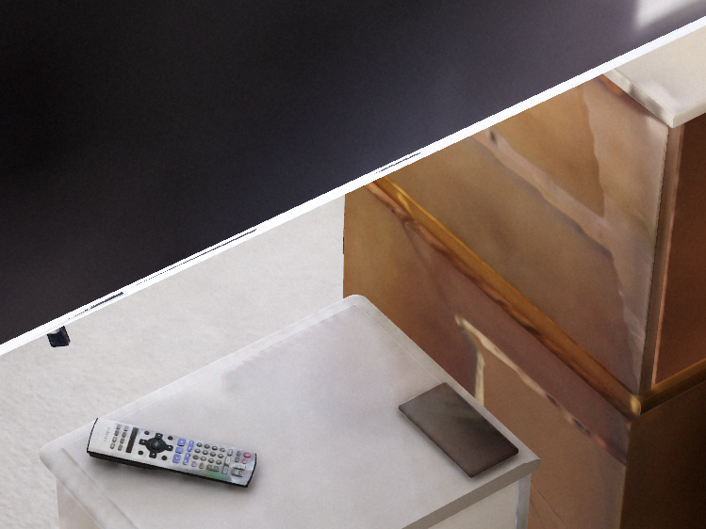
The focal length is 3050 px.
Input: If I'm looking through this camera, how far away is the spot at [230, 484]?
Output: 3.45m
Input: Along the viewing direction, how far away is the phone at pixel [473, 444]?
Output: 3.50m
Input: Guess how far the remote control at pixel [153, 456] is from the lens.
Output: 3.45m
